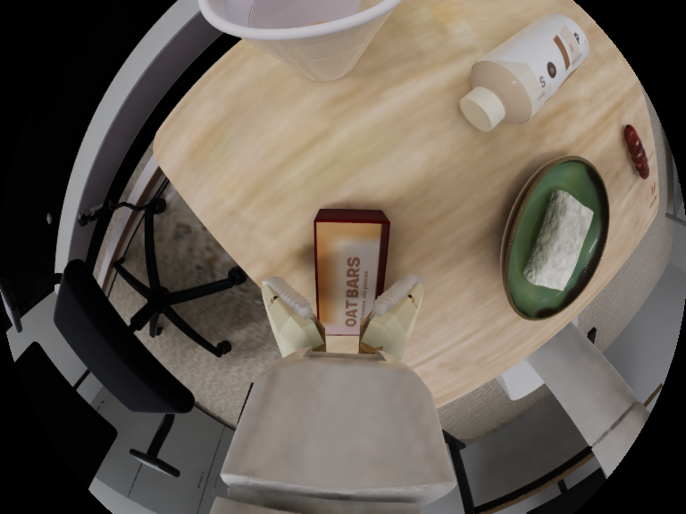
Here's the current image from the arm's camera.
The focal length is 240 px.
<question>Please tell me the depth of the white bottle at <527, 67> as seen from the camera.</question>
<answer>Roughly 10.2 cm</answer>
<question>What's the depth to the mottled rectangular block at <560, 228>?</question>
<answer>Roughly 17.2 cm</answer>
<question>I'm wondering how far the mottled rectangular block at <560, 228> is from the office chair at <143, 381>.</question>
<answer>Roughly 77.2 cm</answer>
